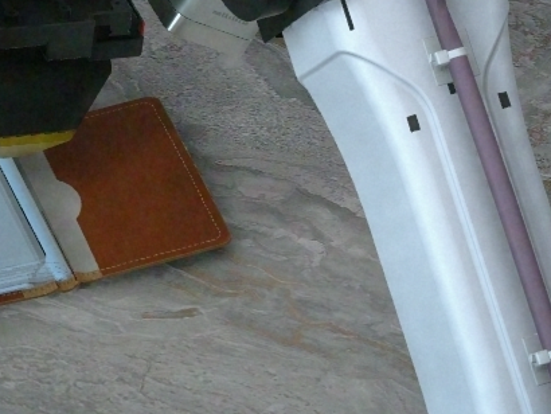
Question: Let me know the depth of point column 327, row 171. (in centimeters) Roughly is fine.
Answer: 151

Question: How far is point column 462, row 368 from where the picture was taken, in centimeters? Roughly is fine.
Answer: 110

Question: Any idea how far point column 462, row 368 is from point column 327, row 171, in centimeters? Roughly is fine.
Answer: 41

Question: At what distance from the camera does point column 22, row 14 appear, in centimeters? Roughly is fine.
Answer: 140

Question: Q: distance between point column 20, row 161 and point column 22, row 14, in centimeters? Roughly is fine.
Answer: 12

